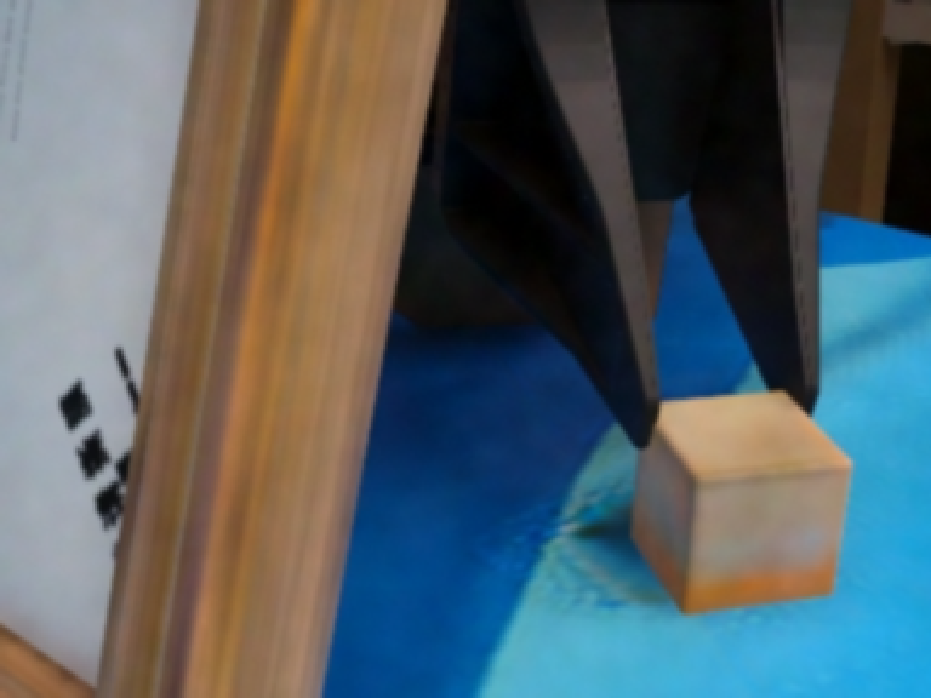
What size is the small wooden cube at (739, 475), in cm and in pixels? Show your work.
Physical size ~ 4.0 cm
Endpoints: (732, 395), (751, 605)
Size in the image = sqrt((751 - 732)**2 + (605 - 395)**2) = 211 px
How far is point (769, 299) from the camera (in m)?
0.276
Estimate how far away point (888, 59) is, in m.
1.236
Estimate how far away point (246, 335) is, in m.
0.143
